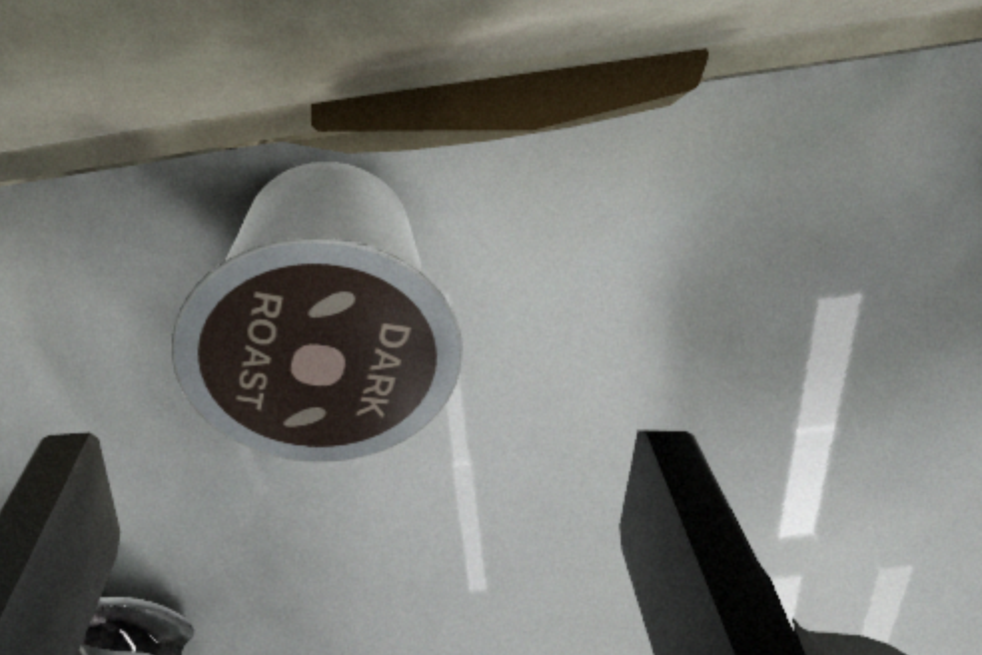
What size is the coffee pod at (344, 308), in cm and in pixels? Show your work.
Actual size ≈ 5.4 cm
Opposite edges: (249, 448), (407, 218)
Size in pixels = √((407 - 249)² + (448 - 218)²) = 279 px
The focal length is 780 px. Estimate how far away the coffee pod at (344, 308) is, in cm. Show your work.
Distance from the camera = focal length × actual size / size in pixels = 780 × 5.4 / 279 = 15.1 cm
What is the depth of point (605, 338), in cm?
19.6
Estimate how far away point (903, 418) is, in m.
0.214
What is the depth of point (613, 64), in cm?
10.7
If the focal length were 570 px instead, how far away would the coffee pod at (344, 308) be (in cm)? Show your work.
Distance from the camera = focal length × actual size / size in pixels = 570 × 5.4 / 279 = 11.0 cm
